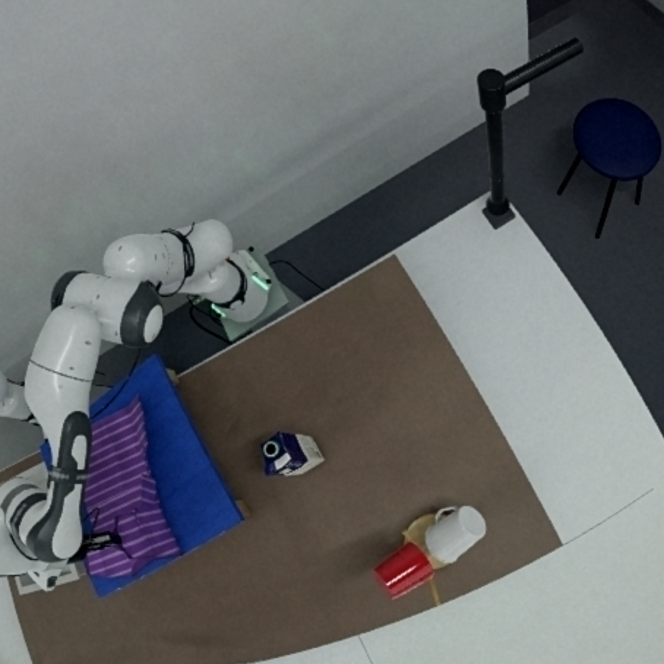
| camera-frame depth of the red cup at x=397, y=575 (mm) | 767 |
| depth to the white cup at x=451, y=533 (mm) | 864 |
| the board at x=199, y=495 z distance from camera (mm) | 1117 |
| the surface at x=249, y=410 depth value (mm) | 1244 |
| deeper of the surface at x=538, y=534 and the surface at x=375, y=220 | surface at x=375, y=220 |
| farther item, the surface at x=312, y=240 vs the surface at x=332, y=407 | surface at x=312, y=240 |
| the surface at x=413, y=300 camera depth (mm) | 1185 |
